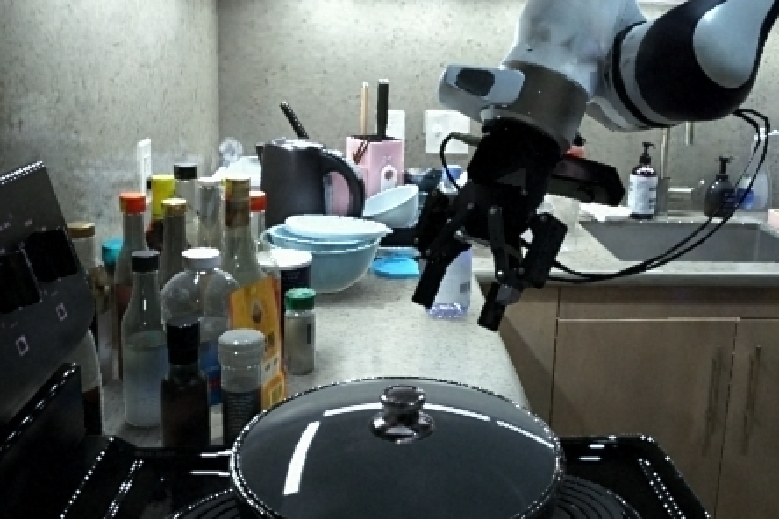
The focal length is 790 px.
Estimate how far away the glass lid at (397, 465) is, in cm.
62.4
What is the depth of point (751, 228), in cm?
221.0
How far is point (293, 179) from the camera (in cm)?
154.3
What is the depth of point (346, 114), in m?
2.13
